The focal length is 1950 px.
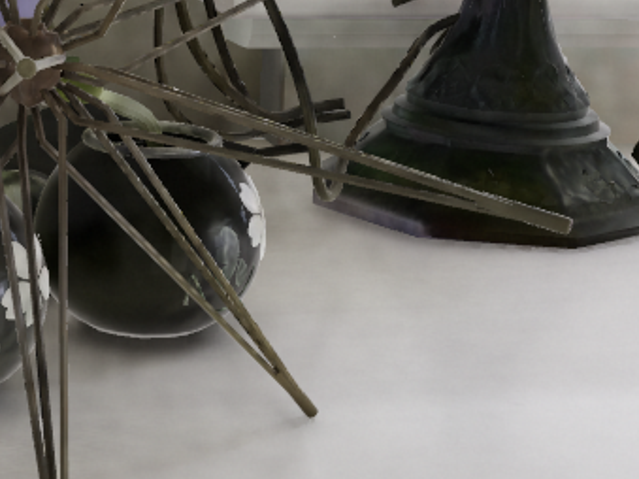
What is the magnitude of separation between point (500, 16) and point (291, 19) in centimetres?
11.3

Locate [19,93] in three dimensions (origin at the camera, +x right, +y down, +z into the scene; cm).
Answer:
(-6.6, -3.2, 42.9)

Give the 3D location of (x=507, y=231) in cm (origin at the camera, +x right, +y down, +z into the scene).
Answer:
(6.7, -0.3, 69.8)

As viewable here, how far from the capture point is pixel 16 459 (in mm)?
473

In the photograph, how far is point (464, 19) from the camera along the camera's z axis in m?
0.74

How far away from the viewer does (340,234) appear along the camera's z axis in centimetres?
70.0

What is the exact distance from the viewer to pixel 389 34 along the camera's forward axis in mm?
825

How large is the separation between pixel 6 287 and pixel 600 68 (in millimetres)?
446

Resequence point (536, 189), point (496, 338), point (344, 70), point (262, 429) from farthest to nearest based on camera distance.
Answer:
1. point (344, 70)
2. point (536, 189)
3. point (496, 338)
4. point (262, 429)

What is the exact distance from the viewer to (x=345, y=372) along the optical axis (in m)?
0.55

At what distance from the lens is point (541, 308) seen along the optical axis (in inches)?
24.62

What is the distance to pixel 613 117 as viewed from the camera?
0.88m

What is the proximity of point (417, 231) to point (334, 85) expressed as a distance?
6.08 inches

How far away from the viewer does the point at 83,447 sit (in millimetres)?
483

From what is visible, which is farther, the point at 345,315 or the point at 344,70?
the point at 344,70

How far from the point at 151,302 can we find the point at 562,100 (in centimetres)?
23.6

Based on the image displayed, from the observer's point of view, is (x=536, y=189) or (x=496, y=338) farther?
(x=536, y=189)
